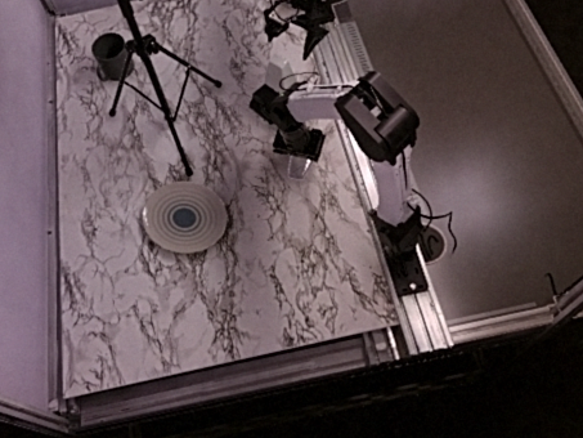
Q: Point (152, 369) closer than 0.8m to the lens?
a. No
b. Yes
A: a
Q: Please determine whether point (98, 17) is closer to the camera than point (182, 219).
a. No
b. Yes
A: a
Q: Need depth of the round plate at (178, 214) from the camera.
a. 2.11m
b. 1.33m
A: b
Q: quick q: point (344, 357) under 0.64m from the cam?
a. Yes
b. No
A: b
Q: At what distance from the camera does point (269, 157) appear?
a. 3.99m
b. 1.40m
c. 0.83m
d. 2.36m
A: b
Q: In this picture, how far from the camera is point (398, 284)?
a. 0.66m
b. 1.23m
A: b
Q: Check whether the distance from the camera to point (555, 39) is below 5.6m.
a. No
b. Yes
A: b
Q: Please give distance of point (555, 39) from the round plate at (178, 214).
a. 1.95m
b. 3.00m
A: a
